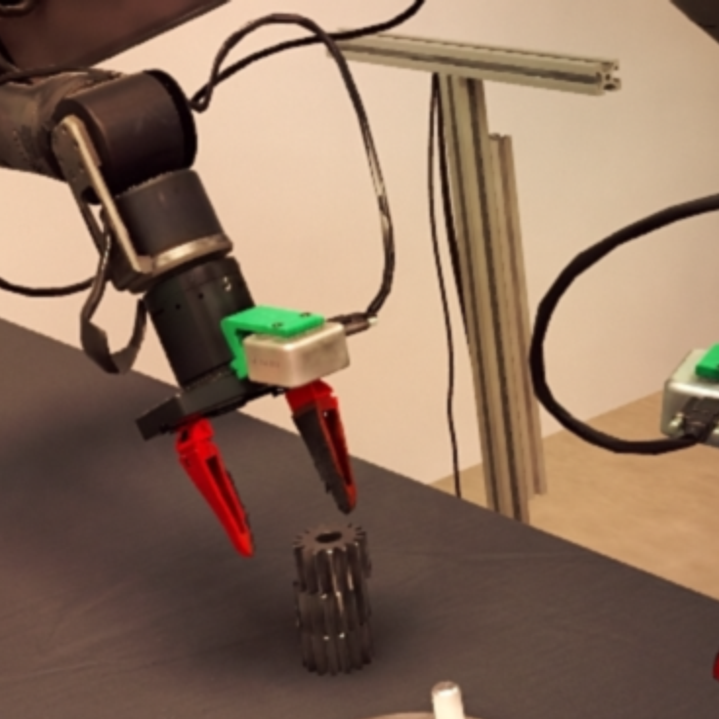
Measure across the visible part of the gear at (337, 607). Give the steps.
True size ≈ 4.5 cm
Endpoints: (295, 607), (371, 607)
Size in pixels = 371 − 295 = 76 px
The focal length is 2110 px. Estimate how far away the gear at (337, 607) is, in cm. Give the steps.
Depth = focal length × true size / size in pixels = 2110 × 4.5 / 76 = 124.9 cm
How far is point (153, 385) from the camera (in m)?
1.749
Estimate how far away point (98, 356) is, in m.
1.139
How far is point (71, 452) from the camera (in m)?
1.633
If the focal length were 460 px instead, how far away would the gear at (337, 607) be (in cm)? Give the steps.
Depth = focal length × true size / size in pixels = 460 × 4.5 / 76 = 27.2 cm
